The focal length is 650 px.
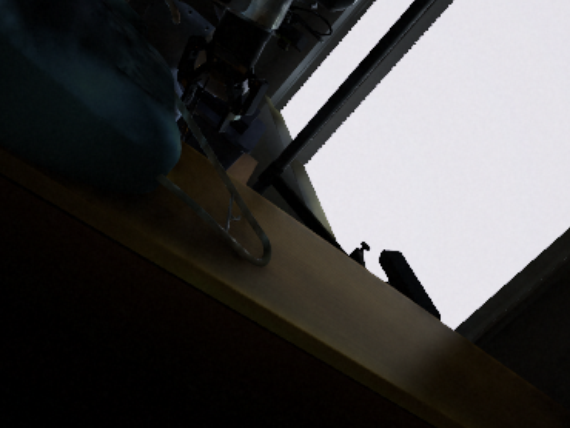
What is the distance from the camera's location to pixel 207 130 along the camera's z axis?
66.18 inches

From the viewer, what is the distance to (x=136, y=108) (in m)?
0.49

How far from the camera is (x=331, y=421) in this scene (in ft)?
2.00

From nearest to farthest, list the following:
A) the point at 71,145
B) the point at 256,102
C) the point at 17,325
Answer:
the point at 71,145 < the point at 17,325 < the point at 256,102

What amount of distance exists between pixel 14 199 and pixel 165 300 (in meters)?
0.14

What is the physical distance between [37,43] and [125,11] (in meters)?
0.14

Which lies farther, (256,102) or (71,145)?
(256,102)

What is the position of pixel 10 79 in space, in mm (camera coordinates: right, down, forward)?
(-174, -85, 406)

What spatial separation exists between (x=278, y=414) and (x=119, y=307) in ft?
0.62

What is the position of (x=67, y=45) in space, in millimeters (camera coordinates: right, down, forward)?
(-155, -119, 457)

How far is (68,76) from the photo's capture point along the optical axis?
43.4 cm

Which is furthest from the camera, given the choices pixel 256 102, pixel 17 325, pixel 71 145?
pixel 256 102

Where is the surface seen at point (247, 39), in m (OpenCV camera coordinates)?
(-0.054, -0.248, 0.923)

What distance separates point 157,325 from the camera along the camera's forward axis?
524 mm

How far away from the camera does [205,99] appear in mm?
1716

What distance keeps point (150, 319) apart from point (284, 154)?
1.19 metres

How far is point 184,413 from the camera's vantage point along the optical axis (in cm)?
57.5

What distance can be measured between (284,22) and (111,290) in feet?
1.91

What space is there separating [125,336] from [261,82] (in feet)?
1.70

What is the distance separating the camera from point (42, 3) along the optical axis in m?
0.46

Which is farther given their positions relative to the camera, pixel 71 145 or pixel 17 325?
pixel 17 325

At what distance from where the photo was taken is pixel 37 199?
45.4cm
